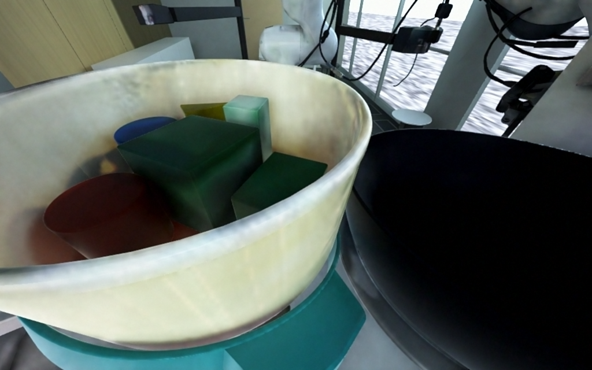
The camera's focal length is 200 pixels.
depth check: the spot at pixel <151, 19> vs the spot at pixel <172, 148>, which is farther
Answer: That would be the spot at pixel <151, 19>.
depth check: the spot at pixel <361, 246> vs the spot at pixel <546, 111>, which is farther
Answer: That would be the spot at pixel <546, 111>.
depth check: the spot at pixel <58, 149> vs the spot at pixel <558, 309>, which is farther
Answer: That would be the spot at pixel <558, 309>.
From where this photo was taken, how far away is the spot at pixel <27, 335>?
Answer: The depth is 3.5in.
